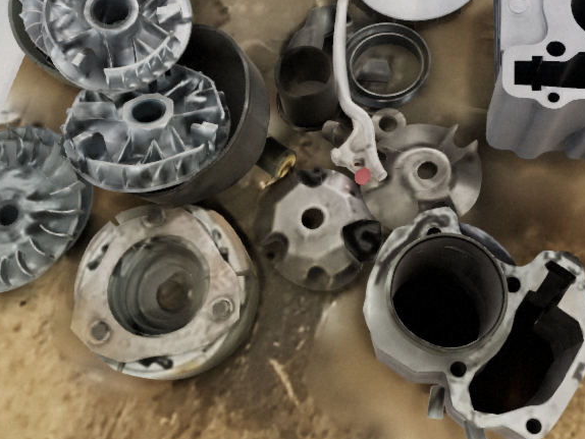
Q1. Depth of the fan pulley near (x=17, y=260) from the viewer?
A1. 434 mm, roughly.

Q2. Is the worn clutch assembly near (x=128, y=310) or point (x=550, y=419) the nearer one?
A2. That would be point (x=550, y=419).

Q3. How far is the worn cylinder block near (x=425, y=284) from where the picture was taken?
A3. Looks like 425 mm.

Q4. Along the viewing direction, how far away is the dull ramp plate near (x=339, y=247)?
A4. 432 mm from the camera.

Q5. Estimate the distance between the camera and point (x=306, y=29).
A5. I'd estimate 499 mm.

